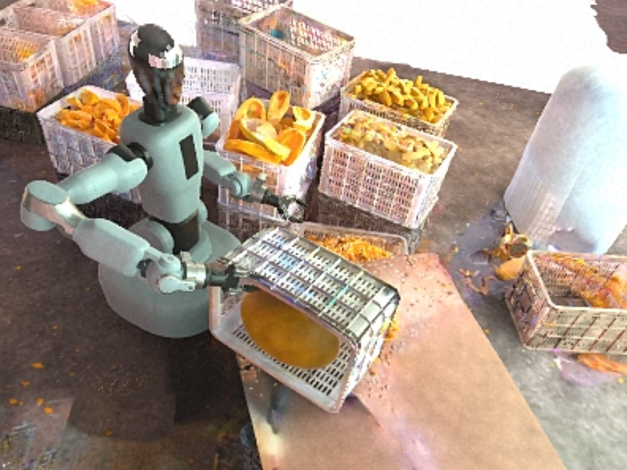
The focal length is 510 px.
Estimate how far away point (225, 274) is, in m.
1.424
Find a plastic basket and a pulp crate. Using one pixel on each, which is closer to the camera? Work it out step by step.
Plastic basket: pixel (357, 323), depth ~ 141.2 cm
Pulp crate: pixel (399, 250), depth ~ 233.0 cm
Compare the depths: 141.2 < 233.0
Answer: plastic basket
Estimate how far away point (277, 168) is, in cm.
208.9
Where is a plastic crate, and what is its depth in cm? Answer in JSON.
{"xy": [304, 81], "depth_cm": 253.4}
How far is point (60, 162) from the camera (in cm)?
237.1
